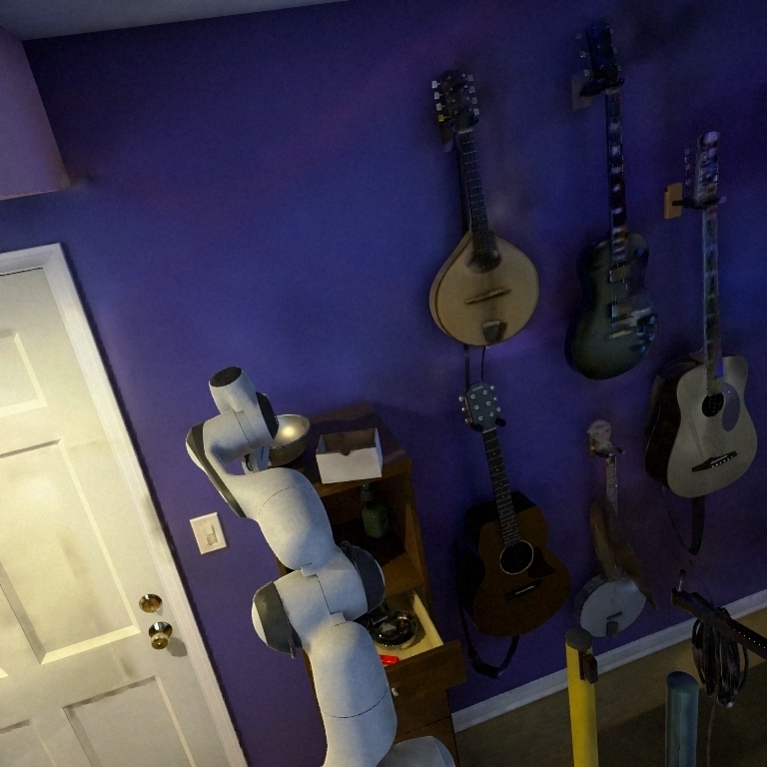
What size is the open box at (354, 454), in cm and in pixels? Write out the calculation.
True size: about 15.2 cm
Edge pixels: (316, 459), (381, 452)
Size in the image = sqrt((381 - 316)^2 + (459 - 452)^2) = 65 px
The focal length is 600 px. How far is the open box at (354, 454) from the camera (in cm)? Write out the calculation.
Distance from the camera = focal length * true size / size in the image = 600 * 15.2 / 65 = 140.3 cm
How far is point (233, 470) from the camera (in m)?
1.777
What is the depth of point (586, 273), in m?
1.726
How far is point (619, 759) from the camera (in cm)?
215.9
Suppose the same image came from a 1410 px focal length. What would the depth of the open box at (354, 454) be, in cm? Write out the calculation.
Distance from the camera = focal length * true size / size in the image = 1410 * 15.2 / 65 = 329.7 cm
